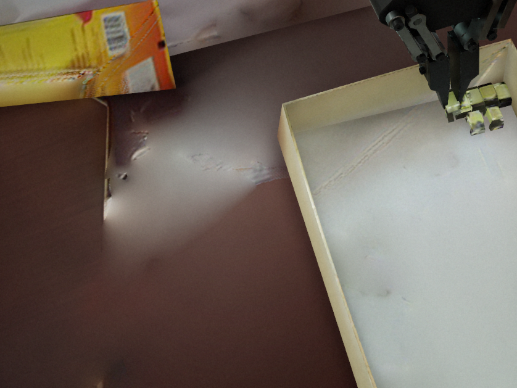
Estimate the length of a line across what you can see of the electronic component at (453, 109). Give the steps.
Real size ≈ 2.0 cm
Edges: (453, 91), (453, 121)
Apparent size = 121 − 91 = 30 px
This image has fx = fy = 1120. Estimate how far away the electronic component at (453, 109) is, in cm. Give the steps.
Distance from the camera = focal length × real size / apparent size = 1120 × 2.0 / 30 = 74.7 cm
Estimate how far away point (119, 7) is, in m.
0.738
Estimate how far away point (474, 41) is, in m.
0.687
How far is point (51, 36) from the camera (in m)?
0.751
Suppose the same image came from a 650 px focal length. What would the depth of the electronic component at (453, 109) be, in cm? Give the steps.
Distance from the camera = focal length × real size / apparent size = 650 × 2.0 / 30 = 43.3 cm
